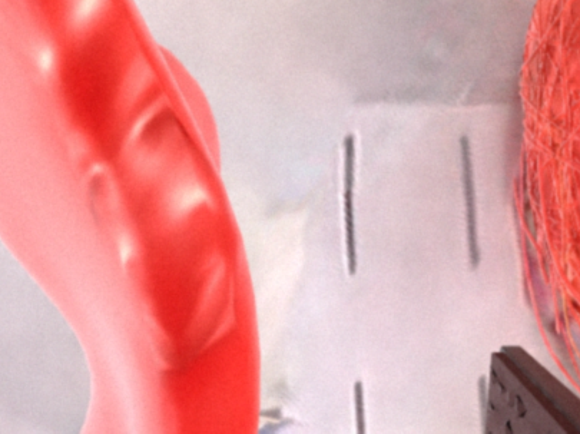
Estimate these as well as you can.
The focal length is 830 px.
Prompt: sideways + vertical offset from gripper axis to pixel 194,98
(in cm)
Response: Left: 0.9 cm / up: 3.5 cm.

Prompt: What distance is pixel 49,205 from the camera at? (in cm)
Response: Around 16.0 cm.

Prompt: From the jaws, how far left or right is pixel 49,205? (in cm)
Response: Left: 3.2 cm.

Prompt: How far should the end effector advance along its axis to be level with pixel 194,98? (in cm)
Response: Around 27.5 cm.

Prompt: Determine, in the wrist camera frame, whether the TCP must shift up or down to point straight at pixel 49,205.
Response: Up.

